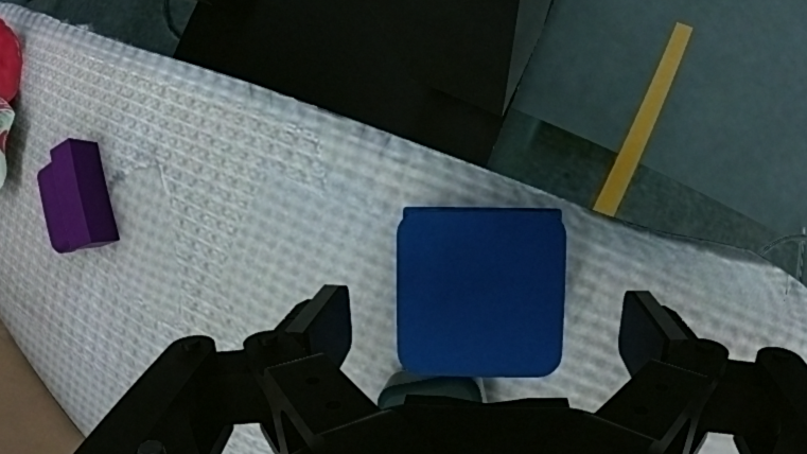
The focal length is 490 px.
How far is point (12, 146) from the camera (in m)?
0.245
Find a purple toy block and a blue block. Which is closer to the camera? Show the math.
Purple toy block: at (81, 169), depth ≈ 22.0 cm
Blue block: at (472, 281), depth ≈ 17.3 cm
Depths: 17.3 < 22.0
Answer: blue block
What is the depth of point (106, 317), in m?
0.246
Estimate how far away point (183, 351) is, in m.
0.098
